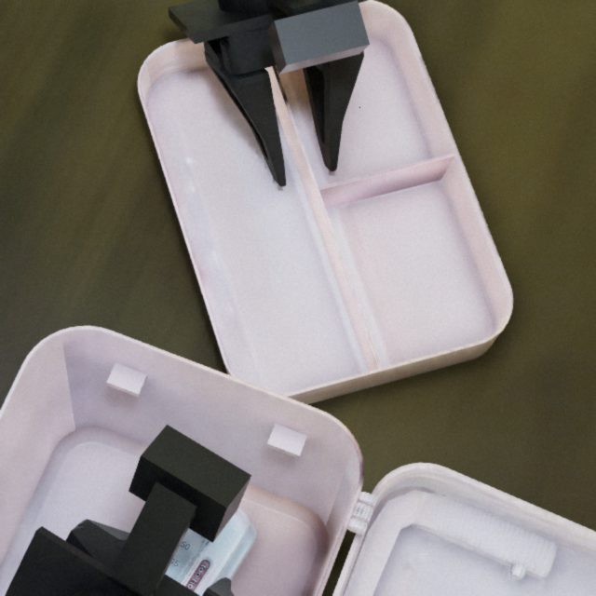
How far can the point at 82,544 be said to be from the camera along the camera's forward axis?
796 millimetres

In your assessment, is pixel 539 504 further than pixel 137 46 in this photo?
No

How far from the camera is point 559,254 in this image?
994 mm

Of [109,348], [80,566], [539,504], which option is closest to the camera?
[80,566]

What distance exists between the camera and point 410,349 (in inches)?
37.89

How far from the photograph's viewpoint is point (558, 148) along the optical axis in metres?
1.02

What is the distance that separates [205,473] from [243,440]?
4.80 inches

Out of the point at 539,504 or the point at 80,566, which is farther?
the point at 539,504

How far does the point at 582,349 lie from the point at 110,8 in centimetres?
33.1

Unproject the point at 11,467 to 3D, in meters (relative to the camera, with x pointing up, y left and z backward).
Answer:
(-0.079, 0.134, -0.847)

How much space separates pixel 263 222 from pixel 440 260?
99mm

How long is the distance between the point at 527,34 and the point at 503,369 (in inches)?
8.28

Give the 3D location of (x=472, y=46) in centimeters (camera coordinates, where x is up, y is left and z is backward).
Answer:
(14.5, -10.1, -104.4)

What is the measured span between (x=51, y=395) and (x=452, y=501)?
19.8cm

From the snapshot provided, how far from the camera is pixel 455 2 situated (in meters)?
1.05

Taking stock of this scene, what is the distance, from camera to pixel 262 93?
936 mm

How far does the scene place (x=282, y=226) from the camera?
38.84 inches

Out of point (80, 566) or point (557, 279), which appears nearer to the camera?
point (80, 566)

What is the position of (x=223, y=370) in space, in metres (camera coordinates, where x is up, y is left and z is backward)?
(-0.038, 0.040, -0.953)

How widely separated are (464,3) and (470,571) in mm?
377

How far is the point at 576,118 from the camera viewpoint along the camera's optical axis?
1029 millimetres

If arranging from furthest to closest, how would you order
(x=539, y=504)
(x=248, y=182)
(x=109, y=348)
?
(x=248, y=182) → (x=539, y=504) → (x=109, y=348)

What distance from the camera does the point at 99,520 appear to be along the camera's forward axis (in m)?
0.91
